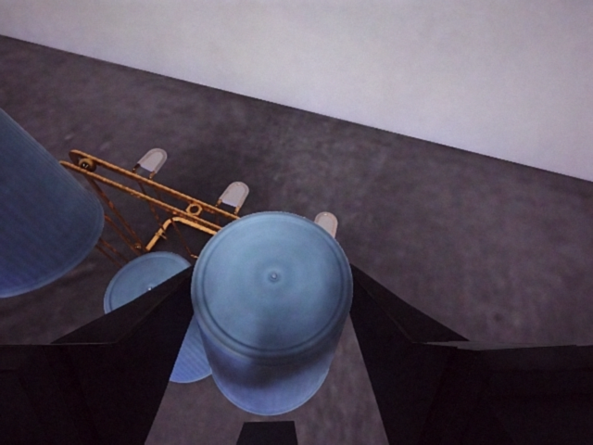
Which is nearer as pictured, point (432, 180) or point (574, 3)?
point (574, 3)

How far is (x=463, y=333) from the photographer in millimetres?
331

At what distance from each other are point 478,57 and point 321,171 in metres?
0.26

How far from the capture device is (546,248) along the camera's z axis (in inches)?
15.69

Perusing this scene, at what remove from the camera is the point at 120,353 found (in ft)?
0.23

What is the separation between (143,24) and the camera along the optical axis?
0.47 m

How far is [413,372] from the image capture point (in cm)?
7.5

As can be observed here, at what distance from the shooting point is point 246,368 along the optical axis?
0.300 ft

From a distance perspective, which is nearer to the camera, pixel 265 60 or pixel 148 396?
pixel 148 396

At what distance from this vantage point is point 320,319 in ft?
0.31

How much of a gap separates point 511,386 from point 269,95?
1.757 ft

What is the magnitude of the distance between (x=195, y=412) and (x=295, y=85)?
0.48 meters

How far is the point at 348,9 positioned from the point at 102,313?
0.48 metres

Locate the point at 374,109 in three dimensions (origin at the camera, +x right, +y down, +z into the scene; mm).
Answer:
(133, -191, 477)

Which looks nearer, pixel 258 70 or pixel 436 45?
pixel 436 45

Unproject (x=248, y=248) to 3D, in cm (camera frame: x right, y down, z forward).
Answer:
(-1.8, 1.0, 10.6)

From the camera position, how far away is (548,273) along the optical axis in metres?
0.38
